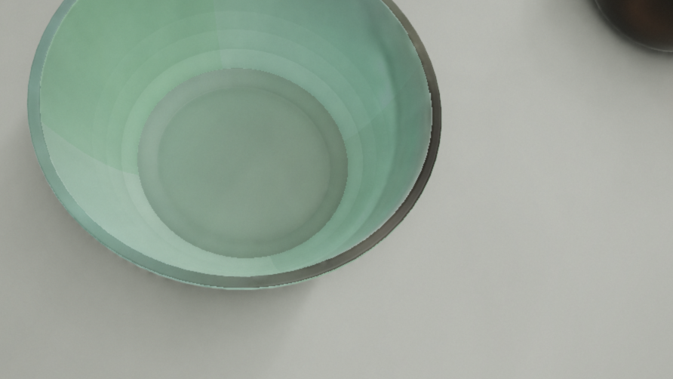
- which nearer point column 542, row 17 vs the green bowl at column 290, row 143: the green bowl at column 290, row 143
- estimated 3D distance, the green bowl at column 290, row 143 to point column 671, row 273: 22.0 cm
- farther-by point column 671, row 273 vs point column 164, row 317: 4.7 cm
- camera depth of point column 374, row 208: 27.7 cm
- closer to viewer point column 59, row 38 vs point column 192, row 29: point column 59, row 38
